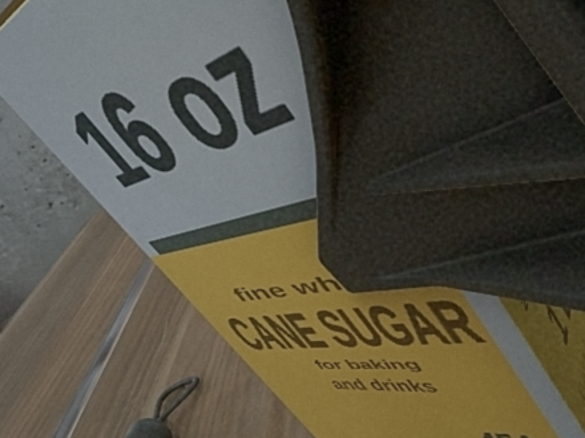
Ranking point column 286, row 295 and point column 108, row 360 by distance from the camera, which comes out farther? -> Point column 108, row 360.
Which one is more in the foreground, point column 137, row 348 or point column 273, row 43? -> Point column 273, row 43.
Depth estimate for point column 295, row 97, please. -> Roughly 0.099 m.
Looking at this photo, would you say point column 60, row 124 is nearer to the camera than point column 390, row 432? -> Yes.
